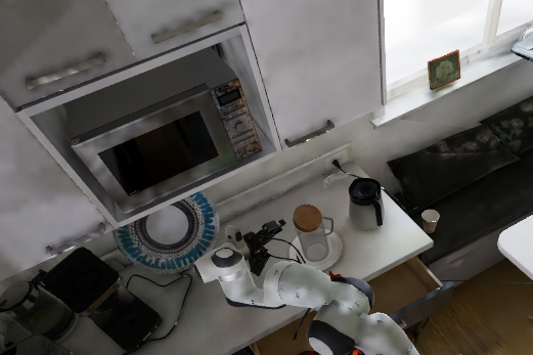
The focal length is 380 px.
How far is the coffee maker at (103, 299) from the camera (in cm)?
136.9
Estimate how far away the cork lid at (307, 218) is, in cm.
144.4
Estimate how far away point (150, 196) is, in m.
1.174
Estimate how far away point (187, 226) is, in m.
1.634
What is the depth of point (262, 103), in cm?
113.1
